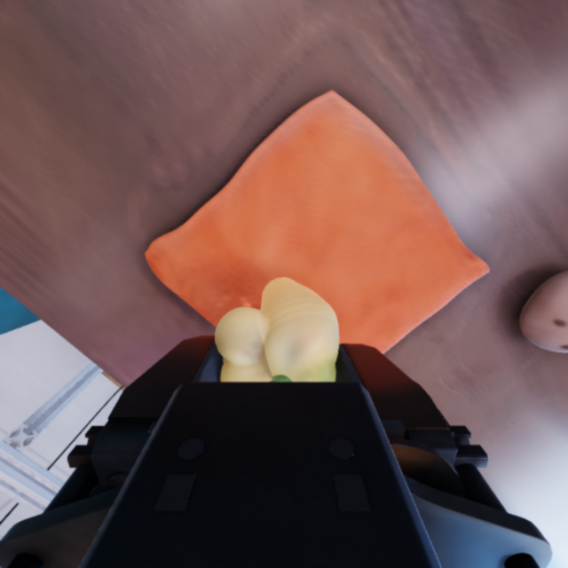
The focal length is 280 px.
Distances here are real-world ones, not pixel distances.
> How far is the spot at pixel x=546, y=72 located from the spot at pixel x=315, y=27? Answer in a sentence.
Taking depth into account, the spot at pixel x=546, y=72 and the spot at pixel x=315, y=27 are 12.8 cm apart.
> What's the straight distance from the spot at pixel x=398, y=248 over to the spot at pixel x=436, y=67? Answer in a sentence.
From the spot at pixel x=398, y=248 to the spot at pixel x=436, y=67 it is 9.8 cm.
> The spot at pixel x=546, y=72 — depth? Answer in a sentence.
The estimated depth of the spot at pixel x=546, y=72 from the camera is 15.5 cm.
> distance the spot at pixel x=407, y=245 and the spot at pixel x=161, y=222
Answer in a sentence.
In the real scene, the spot at pixel x=407, y=245 and the spot at pixel x=161, y=222 are separated by 15.1 cm, point to point.
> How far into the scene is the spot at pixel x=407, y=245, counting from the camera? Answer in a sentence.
The photo places the spot at pixel x=407, y=245 at a depth of 17.2 cm.
